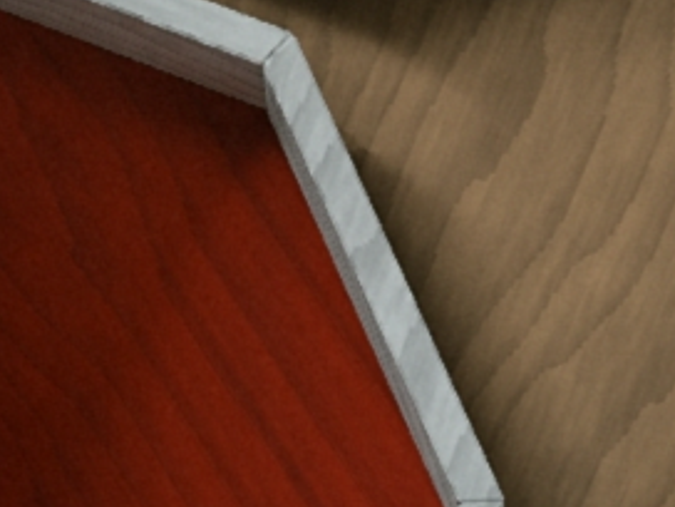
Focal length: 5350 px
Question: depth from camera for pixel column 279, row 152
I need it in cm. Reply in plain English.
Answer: 46.4 cm, roughly.

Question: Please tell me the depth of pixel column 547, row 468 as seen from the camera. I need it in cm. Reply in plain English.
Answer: Roughly 46.4 cm.

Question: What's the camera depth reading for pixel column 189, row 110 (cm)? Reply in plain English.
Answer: The camera is 46.7 cm from pixel column 189, row 110.

